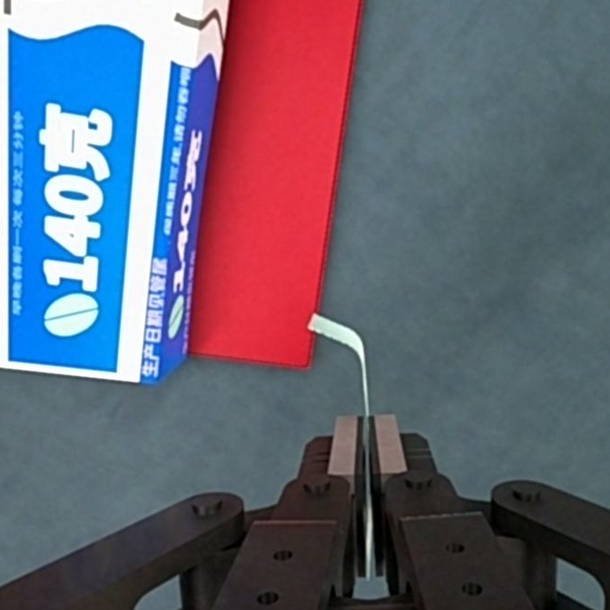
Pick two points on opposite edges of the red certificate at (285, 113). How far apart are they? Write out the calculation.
Real size ≈ 4.7 cm
Edges: (214, 105), (344, 121)
Apparent size = √((344 - 214)² + (121 - 105)²) = 131 px
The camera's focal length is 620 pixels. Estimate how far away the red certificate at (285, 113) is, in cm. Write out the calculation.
Depth = focal length · real size / apparent size = 620 · 4.7 / 131 = 22.2 cm
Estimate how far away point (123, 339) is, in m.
0.203
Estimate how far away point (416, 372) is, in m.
0.252
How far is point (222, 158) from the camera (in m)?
0.227
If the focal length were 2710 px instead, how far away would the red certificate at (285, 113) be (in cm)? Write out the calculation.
Depth = focal length · real size / apparent size = 2710 · 4.7 / 131 = 97.2 cm
